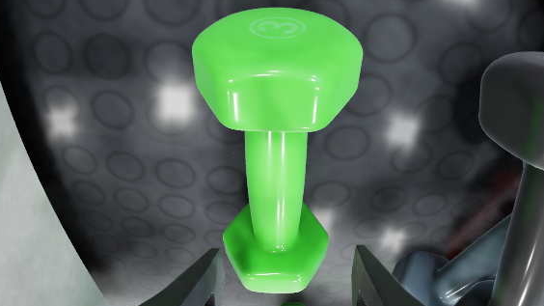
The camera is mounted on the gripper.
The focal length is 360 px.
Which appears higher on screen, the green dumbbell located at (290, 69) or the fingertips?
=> the green dumbbell located at (290, 69)
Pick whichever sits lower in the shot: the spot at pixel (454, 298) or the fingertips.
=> the spot at pixel (454, 298)
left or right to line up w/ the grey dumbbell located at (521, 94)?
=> right
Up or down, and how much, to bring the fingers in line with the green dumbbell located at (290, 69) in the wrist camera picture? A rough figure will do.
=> 2 in up
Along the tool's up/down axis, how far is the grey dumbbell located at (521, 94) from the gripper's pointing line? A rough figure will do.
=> 2 in up
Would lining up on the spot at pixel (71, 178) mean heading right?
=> no
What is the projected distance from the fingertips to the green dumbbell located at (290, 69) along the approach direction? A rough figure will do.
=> approx. 1 in
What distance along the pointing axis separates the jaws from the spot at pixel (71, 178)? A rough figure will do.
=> approx. 4 in
